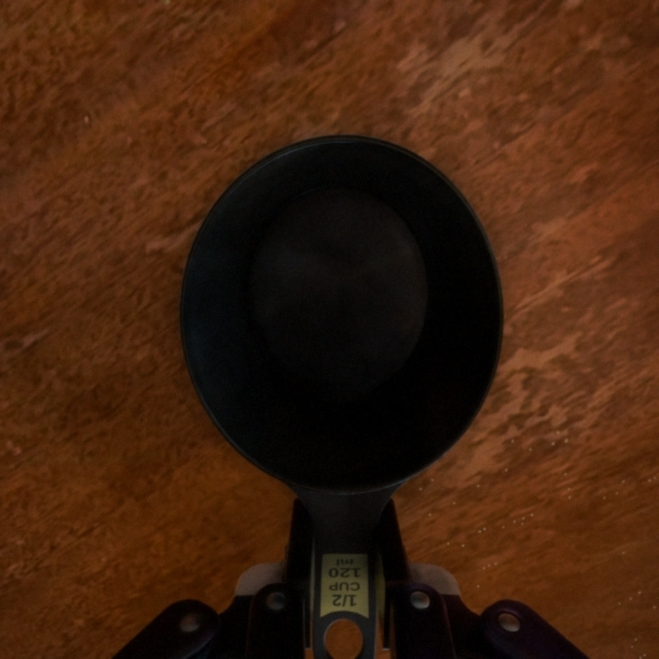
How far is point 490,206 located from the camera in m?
0.153

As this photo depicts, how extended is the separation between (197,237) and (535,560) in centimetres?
17.5

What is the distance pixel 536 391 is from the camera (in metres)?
0.170

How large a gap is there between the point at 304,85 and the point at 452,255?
67 mm

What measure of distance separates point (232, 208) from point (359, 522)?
0.094m

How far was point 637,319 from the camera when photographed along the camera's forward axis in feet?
0.533

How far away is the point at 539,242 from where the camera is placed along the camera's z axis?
0.156m

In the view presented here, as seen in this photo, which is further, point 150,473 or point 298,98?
point 150,473

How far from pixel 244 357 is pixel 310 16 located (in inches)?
3.98

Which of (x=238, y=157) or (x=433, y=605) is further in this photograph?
(x=238, y=157)

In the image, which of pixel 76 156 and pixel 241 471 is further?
pixel 241 471

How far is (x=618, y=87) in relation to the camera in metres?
0.143

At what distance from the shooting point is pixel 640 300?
0.161 metres

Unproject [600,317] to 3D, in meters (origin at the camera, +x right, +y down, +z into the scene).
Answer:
(0.090, -0.004, 0.162)

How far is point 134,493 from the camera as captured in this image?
184mm

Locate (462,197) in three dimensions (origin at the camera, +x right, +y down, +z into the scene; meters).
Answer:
(0.030, -0.030, 0.111)

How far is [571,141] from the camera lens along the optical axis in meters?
0.147
